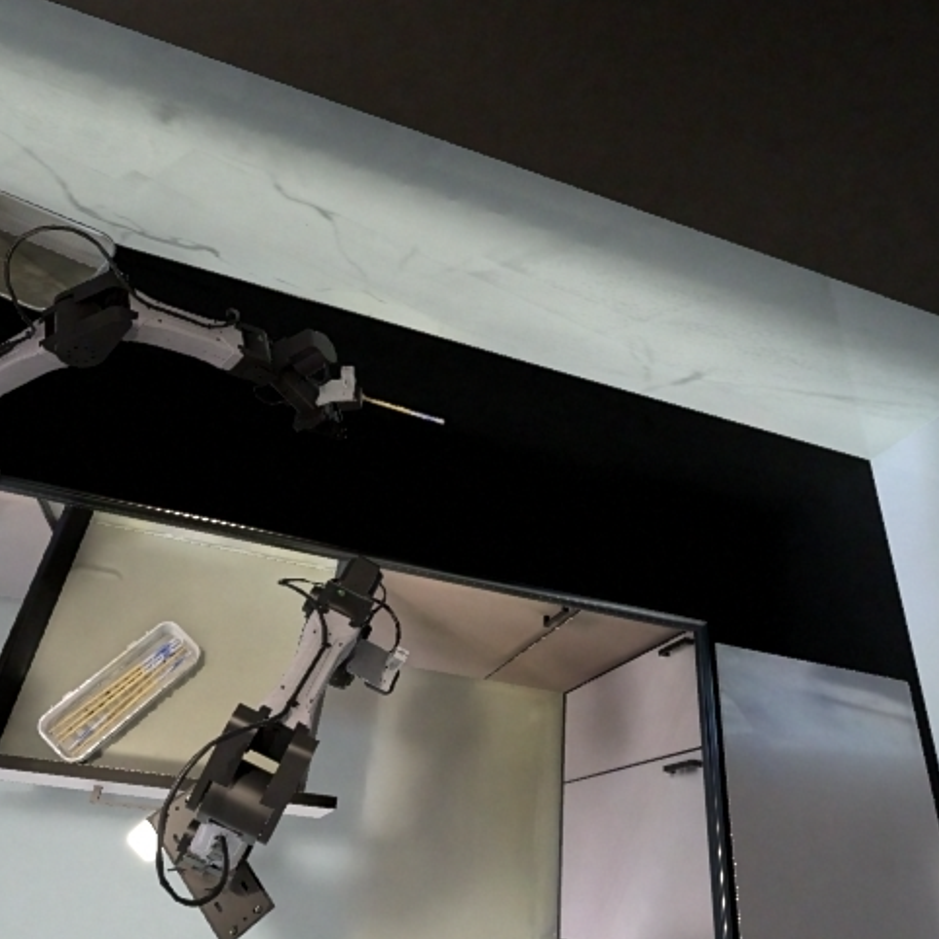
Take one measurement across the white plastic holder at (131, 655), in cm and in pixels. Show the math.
True size: about 10.4 cm
Edges: (101, 668), (139, 714)
Size in pixels = sqrt((139 - 101)^2 + (714 - 668)^2) = 60 px
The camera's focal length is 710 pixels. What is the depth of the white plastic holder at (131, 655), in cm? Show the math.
Distance from the camera = focal length * true size / size in pixels = 710 * 10.4 / 60 = 123.1 cm
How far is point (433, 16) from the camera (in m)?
0.753
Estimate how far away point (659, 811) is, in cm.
154.0
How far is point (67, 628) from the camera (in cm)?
128.1
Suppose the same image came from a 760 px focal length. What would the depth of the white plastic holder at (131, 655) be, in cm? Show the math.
Distance from the camera = focal length * true size / size in pixels = 760 * 10.4 / 60 = 131.7 cm
